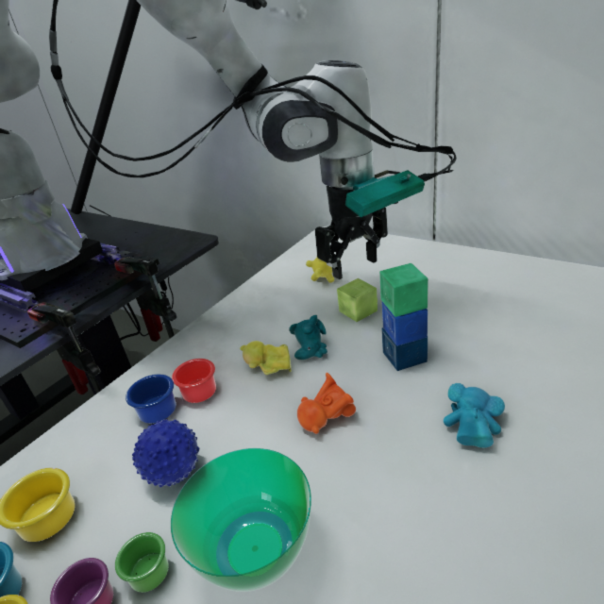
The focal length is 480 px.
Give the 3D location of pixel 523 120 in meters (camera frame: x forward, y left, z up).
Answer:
(0.912, -0.420, 0.345)

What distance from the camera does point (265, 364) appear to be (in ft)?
2.637

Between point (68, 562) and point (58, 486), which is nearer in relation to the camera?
point (68, 562)

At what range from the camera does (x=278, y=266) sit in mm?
1139

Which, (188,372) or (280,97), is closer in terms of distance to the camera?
(280,97)

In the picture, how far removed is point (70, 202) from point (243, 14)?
4.175 feet

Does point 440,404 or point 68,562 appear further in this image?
point 440,404

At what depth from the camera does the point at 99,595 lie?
0.496 m

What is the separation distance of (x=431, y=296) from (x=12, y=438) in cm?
150.3

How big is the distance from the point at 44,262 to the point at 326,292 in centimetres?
54.3

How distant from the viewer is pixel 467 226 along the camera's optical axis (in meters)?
1.085

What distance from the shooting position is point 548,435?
2.096ft

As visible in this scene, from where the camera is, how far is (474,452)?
0.631 m

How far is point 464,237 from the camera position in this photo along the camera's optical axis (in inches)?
43.38

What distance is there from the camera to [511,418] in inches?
26.41

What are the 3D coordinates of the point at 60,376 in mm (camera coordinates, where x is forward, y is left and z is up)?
(1906, 956, -294)

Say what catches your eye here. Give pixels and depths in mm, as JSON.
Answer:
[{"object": "orange toy", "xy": [335, 400], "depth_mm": 692}, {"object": "yellow toy", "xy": [254, 355], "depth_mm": 810}, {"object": "yellow cup", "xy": [27, 509], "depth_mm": 639}, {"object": "light green block", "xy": [357, 303], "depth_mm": 887}, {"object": "dark blue spiky ball", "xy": [153, 457], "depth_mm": 600}, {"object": "large green translucent bowl", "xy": [227, 511], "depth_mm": 584}]

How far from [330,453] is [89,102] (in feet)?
4.980
